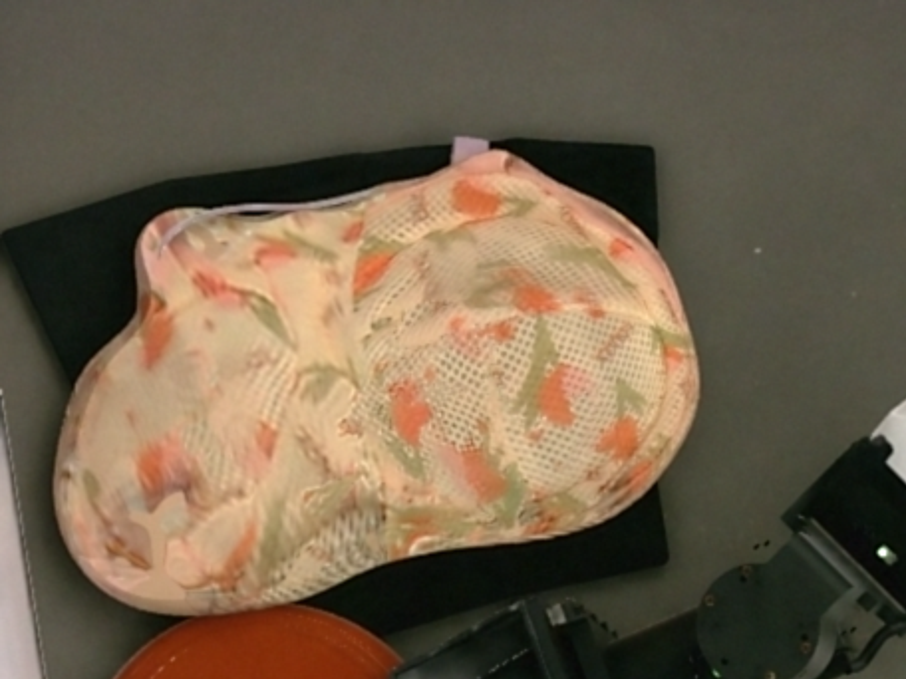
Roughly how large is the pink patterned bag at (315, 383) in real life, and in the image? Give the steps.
Real size: about 30.6 cm
Edges: (57, 448), (677, 293)
Apparent size = sqrt((677 - 57)^2 + (448 - 293)^2) = 639 px
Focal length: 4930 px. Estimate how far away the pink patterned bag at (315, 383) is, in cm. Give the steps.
Distance = focal length * real size / apparent size = 4930 * 30.6 / 639 = 236.1 cm
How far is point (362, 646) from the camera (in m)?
2.335
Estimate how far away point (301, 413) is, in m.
2.363
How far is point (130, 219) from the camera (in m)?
2.403
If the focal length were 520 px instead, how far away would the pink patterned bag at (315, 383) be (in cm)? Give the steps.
Distance = focal length * real size / apparent size = 520 * 30.6 / 639 = 24.9 cm
